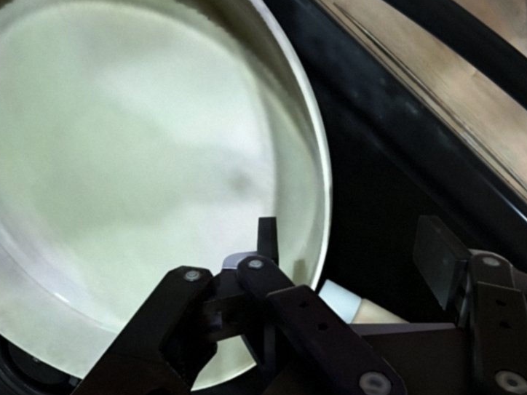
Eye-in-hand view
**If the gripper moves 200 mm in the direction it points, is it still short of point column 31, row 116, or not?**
no

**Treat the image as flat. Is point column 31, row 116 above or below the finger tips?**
above

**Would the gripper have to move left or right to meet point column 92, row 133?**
left

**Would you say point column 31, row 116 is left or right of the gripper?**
left

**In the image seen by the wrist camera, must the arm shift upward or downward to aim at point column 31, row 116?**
up

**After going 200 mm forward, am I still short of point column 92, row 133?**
no

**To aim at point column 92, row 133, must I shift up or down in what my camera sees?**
up

